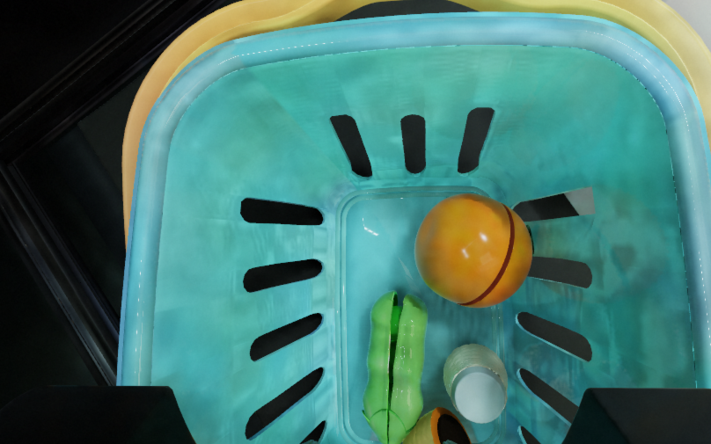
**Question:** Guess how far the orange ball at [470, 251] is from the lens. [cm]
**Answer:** The depth is 17.4cm.

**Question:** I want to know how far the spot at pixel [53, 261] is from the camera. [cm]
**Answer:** I'd estimate 26.6cm.

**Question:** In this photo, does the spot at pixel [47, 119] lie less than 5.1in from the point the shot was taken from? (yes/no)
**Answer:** no

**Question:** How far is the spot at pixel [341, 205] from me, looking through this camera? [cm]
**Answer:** About 24.8cm from the camera.

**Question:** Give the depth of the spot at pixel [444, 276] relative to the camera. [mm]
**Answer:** The camera is 182mm from the spot at pixel [444, 276].

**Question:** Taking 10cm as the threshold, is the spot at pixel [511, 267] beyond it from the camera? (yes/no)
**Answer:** yes

